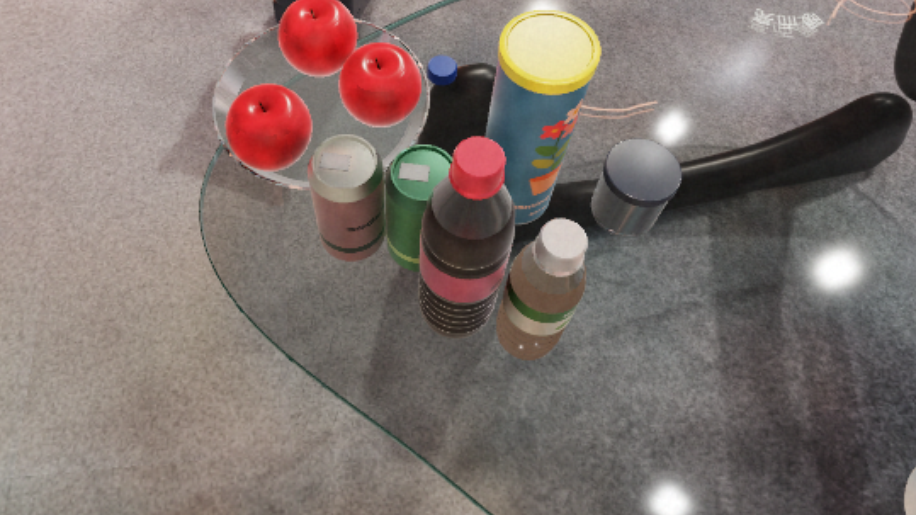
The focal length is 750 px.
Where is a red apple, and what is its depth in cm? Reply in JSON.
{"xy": [260, 128], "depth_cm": 63.0}
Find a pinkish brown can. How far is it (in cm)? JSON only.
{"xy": [354, 198], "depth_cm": 54.9}
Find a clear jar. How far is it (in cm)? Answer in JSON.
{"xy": [629, 182], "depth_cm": 59.8}
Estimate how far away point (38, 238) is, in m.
1.099
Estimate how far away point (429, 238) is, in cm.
48.7
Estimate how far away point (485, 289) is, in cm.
51.8
